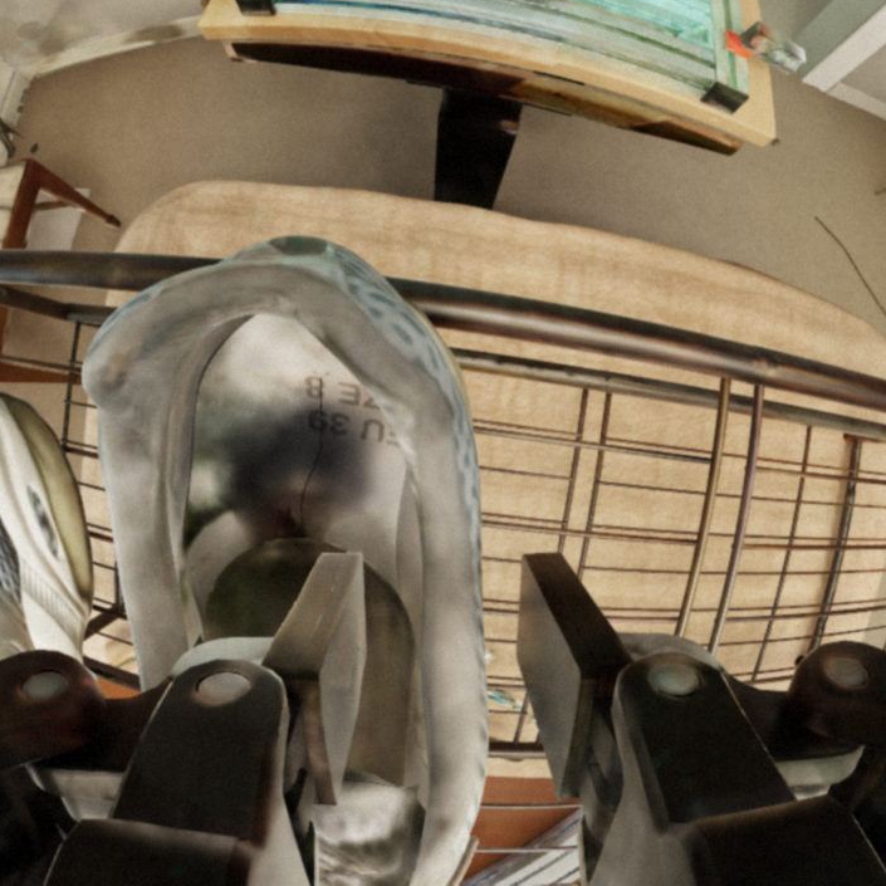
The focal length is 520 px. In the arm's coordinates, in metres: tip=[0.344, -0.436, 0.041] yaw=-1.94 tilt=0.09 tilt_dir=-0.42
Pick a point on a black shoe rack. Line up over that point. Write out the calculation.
Black shoe rack: at (448, 312)
Going straight down, the gripper lands at: (438, 592)
Offset right in the picture ≈ 0.005 m
Offset up in the picture ≈ 0.065 m
Picture right, in the arm's axes = (cos(yaw), sin(yaw)) = (cos(-1.94), sin(-1.94)) = (-0.361, -0.933)
Picture up, in the arm's axes = (-sin(yaw), cos(yaw)) = (0.933, -0.361)
Move = offset right * picture right + offset up * picture up = 0.005 * (-0.361, -0.933) + 0.065 * (0.933, -0.361) = (0.059, -0.028) m
Target = tip + move = (0.344, -0.436) + (0.059, -0.028) = (0.403, -0.464) m
Length of the move = sqrt(0.059^2 + (-0.028)^2) = 0.065 m
Lined up before moving (within 0.02 m)? 0.065 >= 0.02, so no
